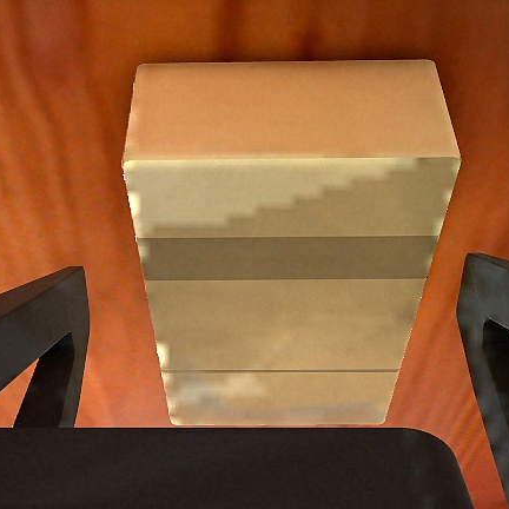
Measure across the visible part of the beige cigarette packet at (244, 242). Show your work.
Physical size: about 5.1 cm
Edges: (136, 244), (438, 241)
Size in pixels = sqrt((438 - 136)^2 + (244 - 241)^2) = 302 px
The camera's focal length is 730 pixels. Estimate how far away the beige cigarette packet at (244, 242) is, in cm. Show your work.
Distance = focal length * physical size / size in pixels = 730 * 5.1 / 302 = 12.3 cm
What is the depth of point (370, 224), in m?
0.121
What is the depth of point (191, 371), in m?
0.158
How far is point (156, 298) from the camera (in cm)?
13.7
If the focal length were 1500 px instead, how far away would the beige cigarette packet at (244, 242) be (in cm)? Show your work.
Distance = focal length * physical size / size in pixels = 1500 * 5.1 / 302 = 25.3 cm
